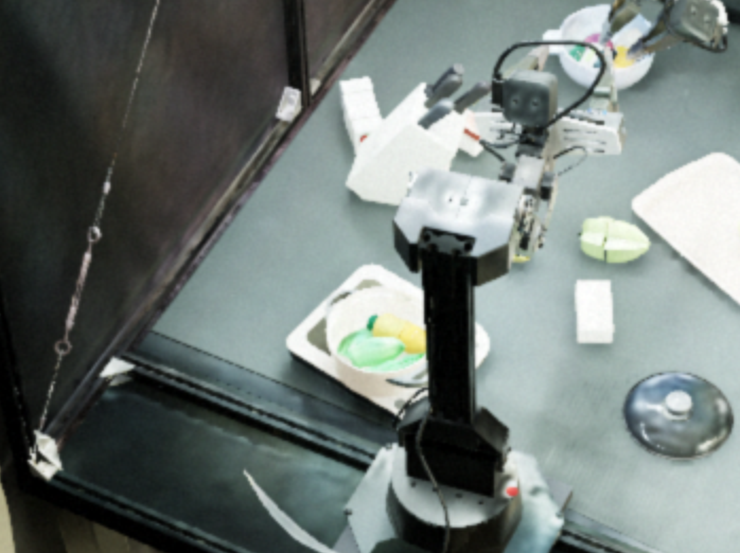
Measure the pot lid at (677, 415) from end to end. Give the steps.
Physical span ≈ 11.7 cm
Endpoints: (621, 415), (733, 415)
Apparent span = 733 - 621 = 112 px
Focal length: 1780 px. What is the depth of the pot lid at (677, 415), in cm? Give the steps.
Depth = focal length × physical span / apparent span = 1780 × 11.7 / 112 = 185.9 cm
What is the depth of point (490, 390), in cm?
192.1
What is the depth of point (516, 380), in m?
1.93
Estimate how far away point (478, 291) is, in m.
2.01
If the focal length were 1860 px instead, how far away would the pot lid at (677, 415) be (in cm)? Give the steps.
Depth = focal length × physical span / apparent span = 1860 × 11.7 / 112 = 194.3 cm
